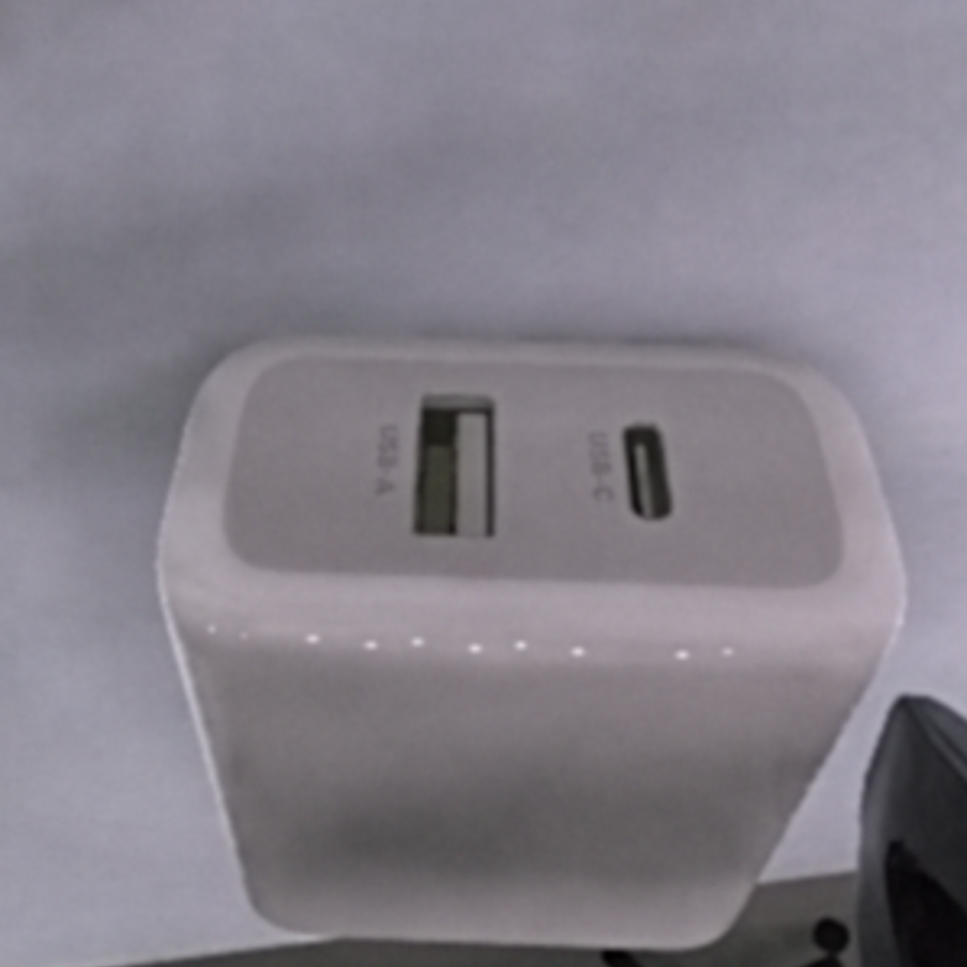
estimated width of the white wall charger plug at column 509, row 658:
4 cm
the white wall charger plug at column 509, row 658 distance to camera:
7 cm
